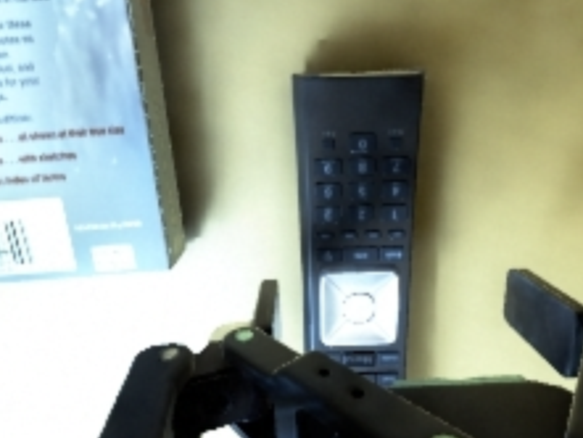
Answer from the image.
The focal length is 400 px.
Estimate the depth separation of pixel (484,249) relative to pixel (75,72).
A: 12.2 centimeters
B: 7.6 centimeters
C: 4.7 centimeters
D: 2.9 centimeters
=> C
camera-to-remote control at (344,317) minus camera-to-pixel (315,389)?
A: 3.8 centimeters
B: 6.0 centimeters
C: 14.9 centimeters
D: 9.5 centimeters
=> D
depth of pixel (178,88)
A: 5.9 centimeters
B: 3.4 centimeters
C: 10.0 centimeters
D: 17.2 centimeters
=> D
